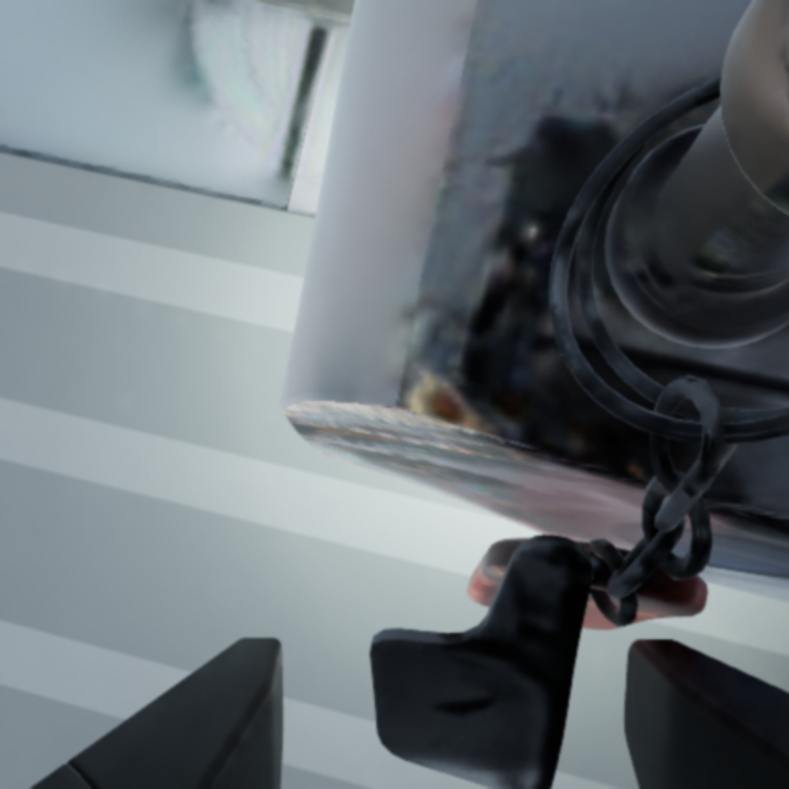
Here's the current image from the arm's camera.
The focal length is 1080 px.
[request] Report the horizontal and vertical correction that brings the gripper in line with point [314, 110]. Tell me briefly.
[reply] Adjust 1.9 cm left and 6.2 cm up.
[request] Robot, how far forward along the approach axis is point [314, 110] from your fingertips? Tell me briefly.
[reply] 22.8 cm along the approach axis.
